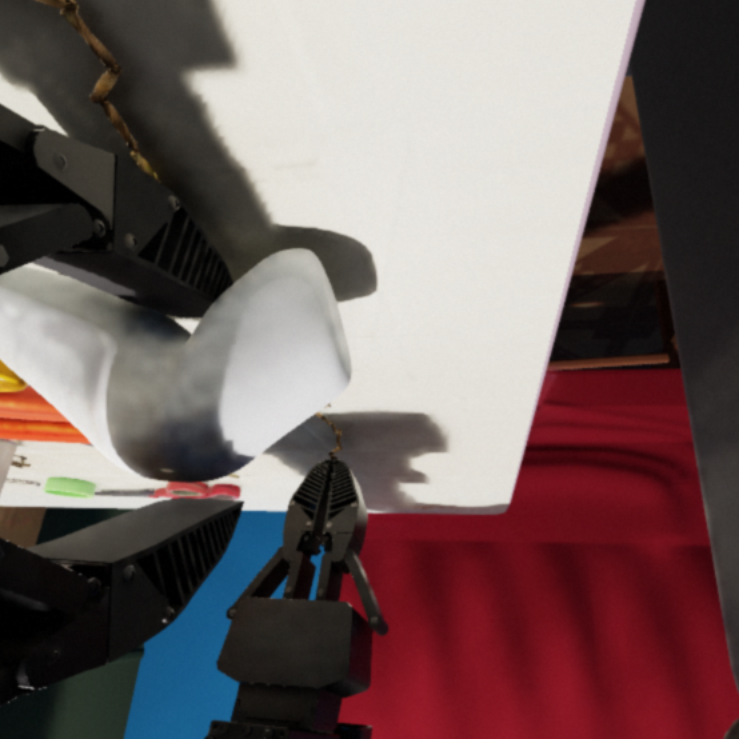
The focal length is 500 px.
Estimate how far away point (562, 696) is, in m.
0.862
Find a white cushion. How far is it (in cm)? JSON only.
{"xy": [167, 394], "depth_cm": 13.5}
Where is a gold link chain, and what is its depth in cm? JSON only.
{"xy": [99, 95], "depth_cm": 11.5}
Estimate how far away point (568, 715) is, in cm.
85.4
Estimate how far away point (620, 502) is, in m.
0.977
